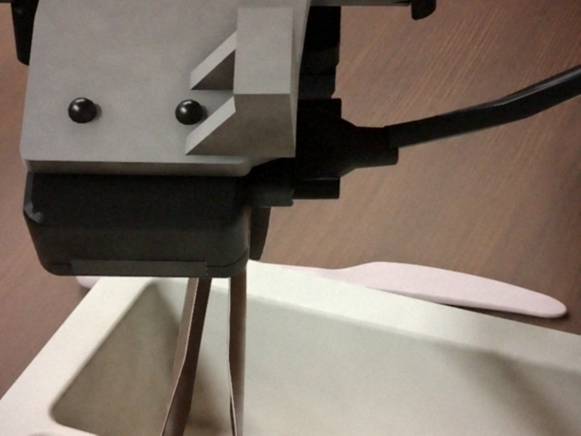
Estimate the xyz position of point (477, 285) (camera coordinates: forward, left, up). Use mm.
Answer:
(649, -65, -24)

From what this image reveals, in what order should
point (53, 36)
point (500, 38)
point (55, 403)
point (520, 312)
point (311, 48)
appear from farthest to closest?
point (500, 38)
point (520, 312)
point (55, 403)
point (311, 48)
point (53, 36)

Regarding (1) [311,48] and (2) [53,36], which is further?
(1) [311,48]

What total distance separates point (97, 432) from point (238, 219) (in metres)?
0.217

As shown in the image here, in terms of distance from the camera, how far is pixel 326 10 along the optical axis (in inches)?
16.49

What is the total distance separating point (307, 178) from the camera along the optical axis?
0.360 meters

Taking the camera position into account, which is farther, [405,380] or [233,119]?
[405,380]

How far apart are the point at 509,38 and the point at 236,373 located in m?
0.405

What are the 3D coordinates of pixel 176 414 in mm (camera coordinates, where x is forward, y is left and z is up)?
(427, 26, -45)

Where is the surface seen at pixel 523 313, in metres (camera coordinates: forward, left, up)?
(0.637, -0.080, -0.033)

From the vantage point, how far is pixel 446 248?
0.674 m

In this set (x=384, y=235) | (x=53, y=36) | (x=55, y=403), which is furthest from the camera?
(x=384, y=235)

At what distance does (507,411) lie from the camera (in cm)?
55.2

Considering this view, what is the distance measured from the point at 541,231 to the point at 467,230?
2.7cm

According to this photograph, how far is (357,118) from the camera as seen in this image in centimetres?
75.0

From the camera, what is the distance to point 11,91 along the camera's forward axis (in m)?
0.782

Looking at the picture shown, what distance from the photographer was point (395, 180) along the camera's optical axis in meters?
0.712

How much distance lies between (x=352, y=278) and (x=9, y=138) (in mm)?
176

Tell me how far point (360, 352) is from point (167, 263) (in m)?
0.207

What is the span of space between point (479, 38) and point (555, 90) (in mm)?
437

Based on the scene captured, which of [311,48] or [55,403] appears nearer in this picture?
[311,48]

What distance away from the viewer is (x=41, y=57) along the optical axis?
14.32 inches

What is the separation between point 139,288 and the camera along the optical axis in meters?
0.577
